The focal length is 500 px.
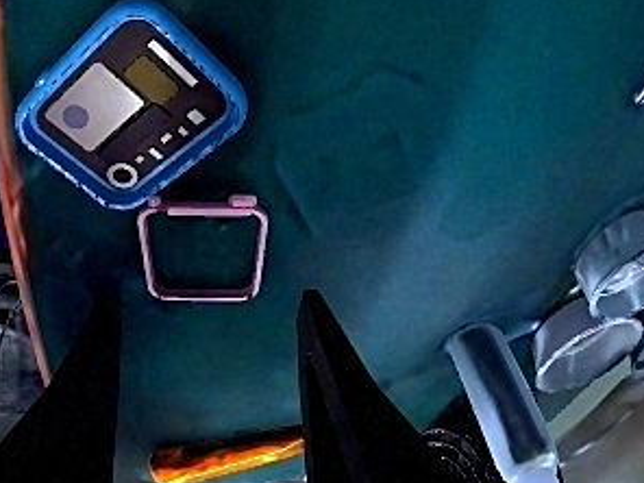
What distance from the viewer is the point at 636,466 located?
284 millimetres

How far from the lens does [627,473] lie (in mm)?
290

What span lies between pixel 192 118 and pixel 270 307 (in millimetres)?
80

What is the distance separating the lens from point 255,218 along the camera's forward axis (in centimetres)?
14.0

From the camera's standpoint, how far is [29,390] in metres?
0.792

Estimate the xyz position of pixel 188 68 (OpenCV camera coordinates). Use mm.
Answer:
(-27, -37, 99)

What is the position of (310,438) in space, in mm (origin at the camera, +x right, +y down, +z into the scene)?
(-1, 46, 113)

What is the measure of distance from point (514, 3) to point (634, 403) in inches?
9.61

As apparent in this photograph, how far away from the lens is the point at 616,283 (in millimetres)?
187

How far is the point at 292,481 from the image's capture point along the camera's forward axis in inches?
11.91

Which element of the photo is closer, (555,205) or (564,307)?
(555,205)

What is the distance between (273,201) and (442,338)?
10.5cm

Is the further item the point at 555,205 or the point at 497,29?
the point at 555,205

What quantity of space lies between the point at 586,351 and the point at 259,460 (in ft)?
0.559

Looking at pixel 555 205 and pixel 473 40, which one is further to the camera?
pixel 555 205

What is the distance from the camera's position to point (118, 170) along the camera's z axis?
114 millimetres

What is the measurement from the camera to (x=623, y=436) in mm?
268
